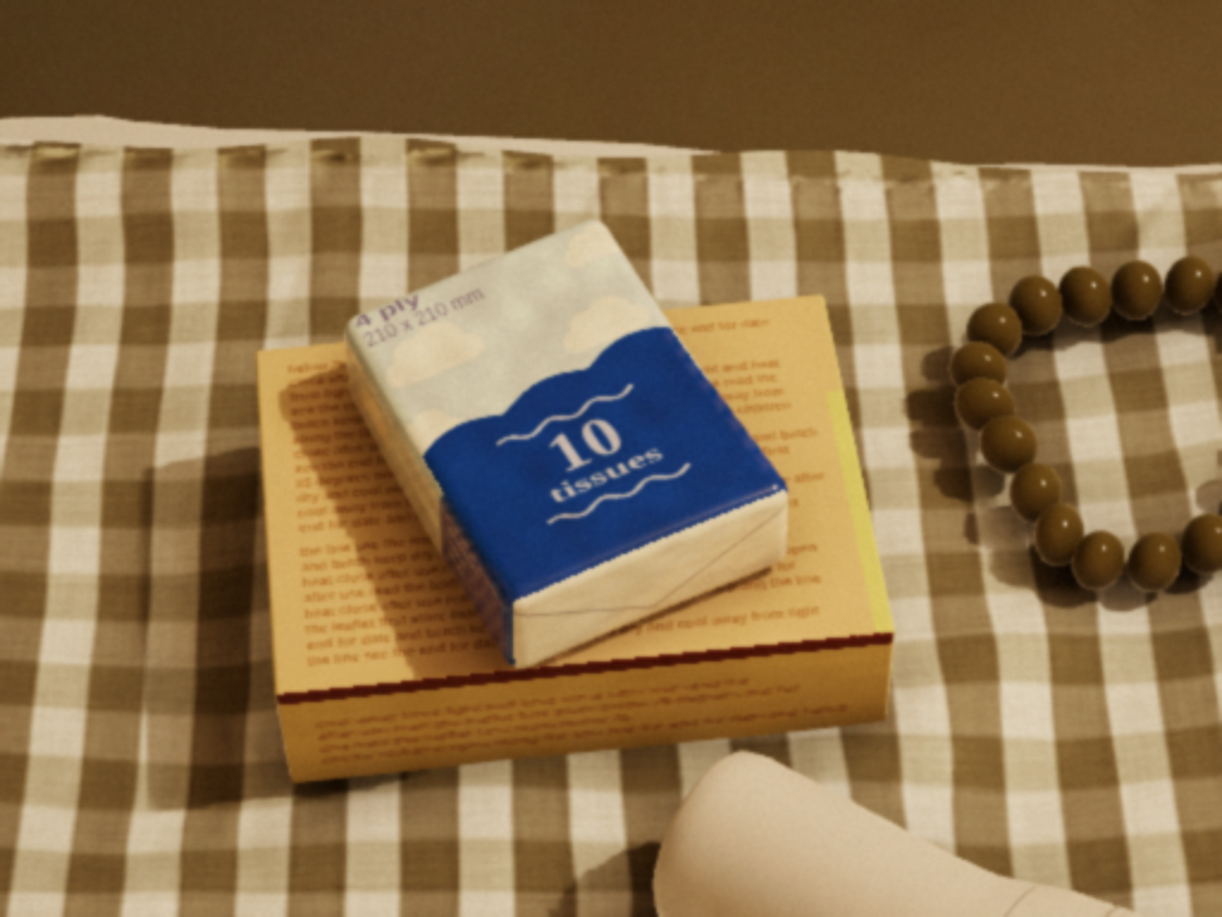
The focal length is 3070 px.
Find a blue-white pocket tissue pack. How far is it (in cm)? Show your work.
Pixel: (526, 357)
Edge pixels: (420, 521), (699, 366)
Size in pixels = sqrt((699 - 420)^2 + (521 - 366)^2) = 319 px
Actual size ≈ 5.5 cm
Distance = focal length * actual size / size in pixels = 3070 * 5.5 / 319 = 52.9 cm
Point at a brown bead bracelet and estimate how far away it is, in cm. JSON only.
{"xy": [1132, 294], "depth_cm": 58.6}
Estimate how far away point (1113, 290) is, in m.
0.590
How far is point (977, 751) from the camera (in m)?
0.536
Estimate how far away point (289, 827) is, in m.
0.531
